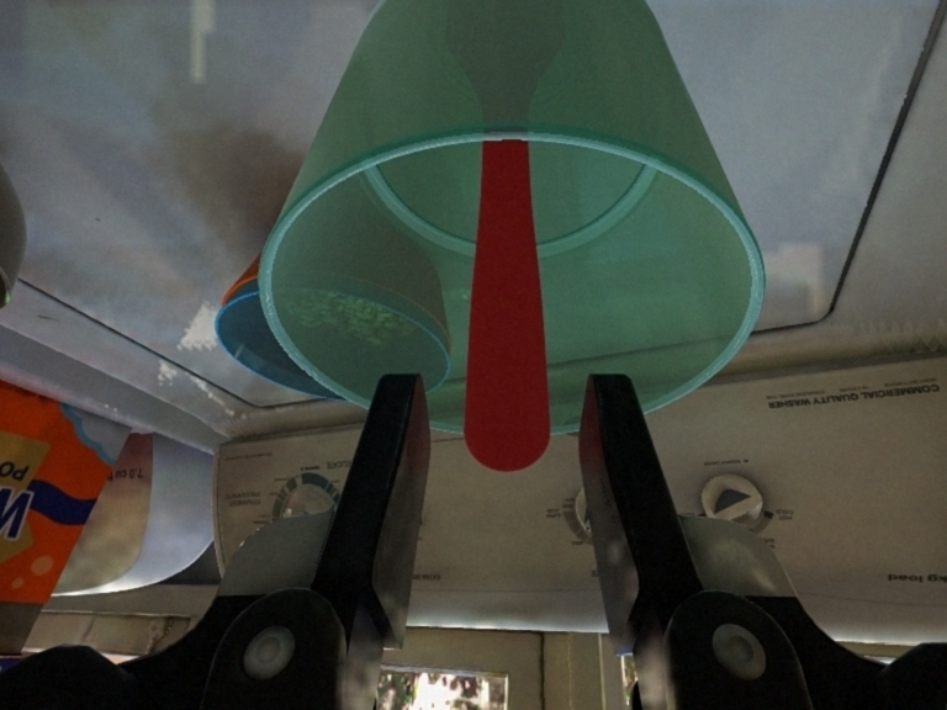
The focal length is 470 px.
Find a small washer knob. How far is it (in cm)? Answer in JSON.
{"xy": [729, 504], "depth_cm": 32.6}
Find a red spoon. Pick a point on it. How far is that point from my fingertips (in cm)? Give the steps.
Where the fingertips would meet: pixel (504, 408), depth ≈ 8.8 cm
Red spoon: pixel (518, 433), depth ≈ 11.2 cm
Forward = object depth - fingertip depth = 11.2 - 8.8 = 2.4 cm
Right of the fingertips ≈ 0.3 cm
Down from the fingertips ≈ 0.9 cm
Distance = sqrt(forward^2 + right^2 + down^2) = sqrt(2.4^2 + 0.3^2 + 0.9^2) = 2.6 cm
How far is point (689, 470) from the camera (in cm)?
35.0
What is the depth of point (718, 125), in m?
0.196
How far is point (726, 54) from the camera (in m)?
0.173
